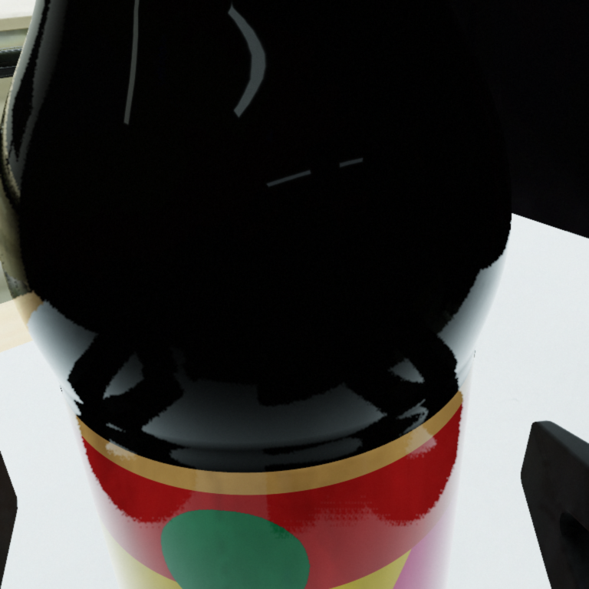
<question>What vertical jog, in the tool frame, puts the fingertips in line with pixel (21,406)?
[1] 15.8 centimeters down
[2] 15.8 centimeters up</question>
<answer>1</answer>
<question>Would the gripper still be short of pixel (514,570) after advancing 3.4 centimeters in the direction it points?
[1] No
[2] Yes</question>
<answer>2</answer>
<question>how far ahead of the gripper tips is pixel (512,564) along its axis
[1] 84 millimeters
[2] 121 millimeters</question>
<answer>1</answer>
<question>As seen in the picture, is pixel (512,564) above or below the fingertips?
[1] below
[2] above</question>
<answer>1</answer>
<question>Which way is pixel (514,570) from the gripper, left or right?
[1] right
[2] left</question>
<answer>1</answer>
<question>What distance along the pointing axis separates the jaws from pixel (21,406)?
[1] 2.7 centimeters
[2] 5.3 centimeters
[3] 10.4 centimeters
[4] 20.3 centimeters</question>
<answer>4</answer>
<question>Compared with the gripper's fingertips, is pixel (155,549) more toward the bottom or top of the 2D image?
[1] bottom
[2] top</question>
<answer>1</answer>
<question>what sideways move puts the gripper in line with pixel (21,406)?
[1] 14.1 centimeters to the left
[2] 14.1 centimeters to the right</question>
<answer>1</answer>
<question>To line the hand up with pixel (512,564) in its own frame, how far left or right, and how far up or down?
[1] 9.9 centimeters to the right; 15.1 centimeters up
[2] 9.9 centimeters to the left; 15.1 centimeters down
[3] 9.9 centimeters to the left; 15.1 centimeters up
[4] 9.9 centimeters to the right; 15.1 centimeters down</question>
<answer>4</answer>
